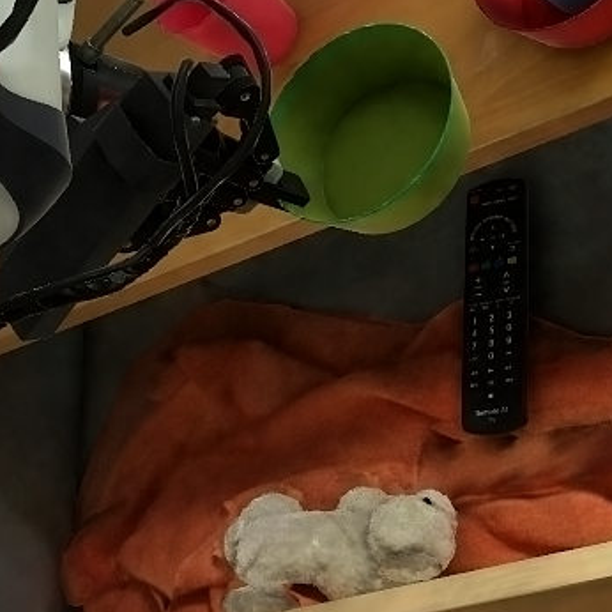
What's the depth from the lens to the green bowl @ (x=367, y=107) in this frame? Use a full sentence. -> The green bowl @ (x=367, y=107) is at a depth of 866 mm.
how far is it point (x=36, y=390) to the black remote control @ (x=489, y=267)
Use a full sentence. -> The straight-line distance between point (x=36, y=390) and the black remote control @ (x=489, y=267) is 467 mm.
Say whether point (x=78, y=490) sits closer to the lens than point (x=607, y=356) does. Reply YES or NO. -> NO.
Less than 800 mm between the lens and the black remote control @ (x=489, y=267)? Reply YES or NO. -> NO.
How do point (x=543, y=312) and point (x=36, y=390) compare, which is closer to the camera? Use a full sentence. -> Of point (x=543, y=312) and point (x=36, y=390), the lower depth value goes to point (x=543, y=312).
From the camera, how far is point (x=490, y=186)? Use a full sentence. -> Point (x=490, y=186) lies at roughly 1188 mm from the camera.
